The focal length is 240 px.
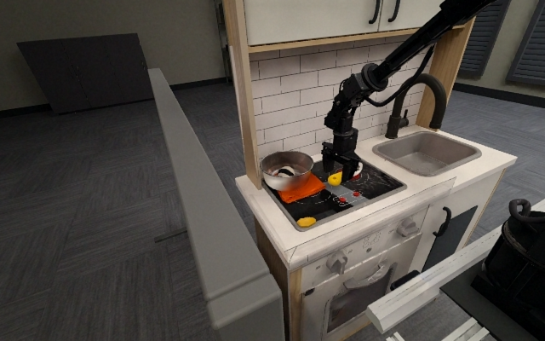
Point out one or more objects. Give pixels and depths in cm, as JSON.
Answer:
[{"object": "oven knob", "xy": [410, 225], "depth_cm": 50.3}, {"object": "silver metal container", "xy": [273, 160], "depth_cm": 58.8}, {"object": "orange cloth", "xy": [292, 196], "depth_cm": 51.1}]

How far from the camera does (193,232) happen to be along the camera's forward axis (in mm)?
192

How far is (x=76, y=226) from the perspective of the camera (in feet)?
4.705

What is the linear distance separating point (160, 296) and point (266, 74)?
1013 millimetres

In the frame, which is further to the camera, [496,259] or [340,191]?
[340,191]

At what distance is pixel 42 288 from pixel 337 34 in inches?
60.82

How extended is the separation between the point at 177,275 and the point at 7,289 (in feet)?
2.535

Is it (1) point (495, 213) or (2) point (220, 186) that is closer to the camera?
(2) point (220, 186)

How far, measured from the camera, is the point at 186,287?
1060mm

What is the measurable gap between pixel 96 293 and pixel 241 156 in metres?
1.289

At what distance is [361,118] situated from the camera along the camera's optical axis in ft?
2.291

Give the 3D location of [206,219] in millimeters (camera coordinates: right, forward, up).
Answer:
(-55, 203, -41)

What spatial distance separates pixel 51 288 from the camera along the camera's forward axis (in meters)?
1.095

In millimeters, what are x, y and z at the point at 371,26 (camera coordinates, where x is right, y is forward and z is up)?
(205, 502, 296)

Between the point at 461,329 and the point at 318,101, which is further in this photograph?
the point at 318,101

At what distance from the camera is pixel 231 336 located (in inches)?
5.59

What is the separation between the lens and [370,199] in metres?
0.502

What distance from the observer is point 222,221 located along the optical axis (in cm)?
20.1
